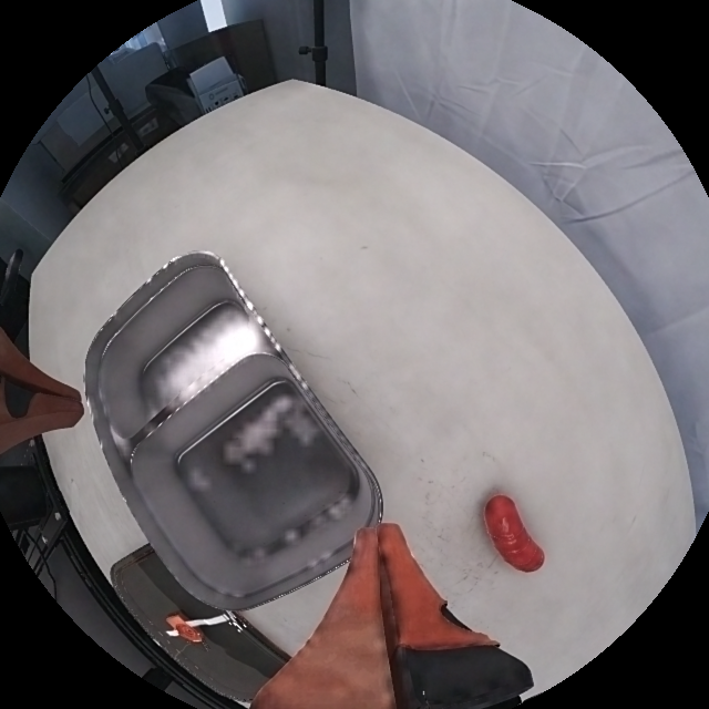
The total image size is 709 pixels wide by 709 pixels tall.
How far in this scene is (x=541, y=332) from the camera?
8.12 inches

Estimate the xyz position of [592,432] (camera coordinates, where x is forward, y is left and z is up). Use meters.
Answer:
(0.182, -0.236, -0.077)

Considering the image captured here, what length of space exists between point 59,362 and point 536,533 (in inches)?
22.25

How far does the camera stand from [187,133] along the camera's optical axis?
0.970ft

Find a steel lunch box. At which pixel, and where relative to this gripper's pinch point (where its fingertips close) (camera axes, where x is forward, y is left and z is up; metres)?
(222, 439), offset (0.099, 0.108, 0.003)

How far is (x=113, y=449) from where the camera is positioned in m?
0.123

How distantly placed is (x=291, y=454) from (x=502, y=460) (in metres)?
0.163

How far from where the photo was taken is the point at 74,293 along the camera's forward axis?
21.5 cm

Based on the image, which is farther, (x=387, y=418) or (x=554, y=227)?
(x=554, y=227)

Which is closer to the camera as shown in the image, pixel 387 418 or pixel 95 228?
pixel 387 418

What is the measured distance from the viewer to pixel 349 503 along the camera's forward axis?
167 mm

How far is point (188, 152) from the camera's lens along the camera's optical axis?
0.903ft

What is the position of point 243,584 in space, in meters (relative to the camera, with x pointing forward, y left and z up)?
(0.120, 0.074, -0.153)

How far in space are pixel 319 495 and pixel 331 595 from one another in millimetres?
93

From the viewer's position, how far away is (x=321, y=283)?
0.700ft

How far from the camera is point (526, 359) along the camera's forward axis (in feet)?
0.655

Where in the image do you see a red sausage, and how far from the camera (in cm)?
[511, 527], 14.0 cm

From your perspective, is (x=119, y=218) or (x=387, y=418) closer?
(x=387, y=418)

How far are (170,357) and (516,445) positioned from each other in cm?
30.2
